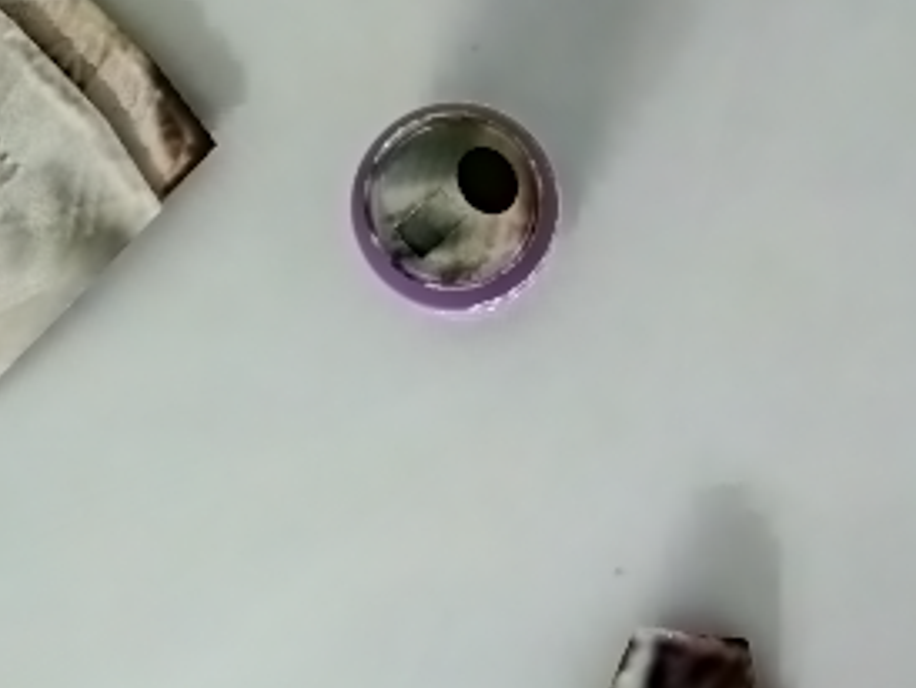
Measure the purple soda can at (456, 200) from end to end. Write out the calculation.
Real size: about 6.9 cm
Edge pixels: (456, 100), (456, 319)
Size in the image = 319 - 100 = 219 px
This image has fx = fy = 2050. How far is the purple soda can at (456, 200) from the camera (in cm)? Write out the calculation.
Distance = focal length * real size / size in the image = 2050 * 6.9 / 219 = 64.6 cm
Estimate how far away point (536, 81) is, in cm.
74.6
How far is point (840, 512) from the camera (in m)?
0.733
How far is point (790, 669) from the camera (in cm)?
72.8
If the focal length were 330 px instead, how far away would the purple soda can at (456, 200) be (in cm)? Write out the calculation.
Distance = focal length * real size / size in the image = 330 * 6.9 / 219 = 10.4 cm
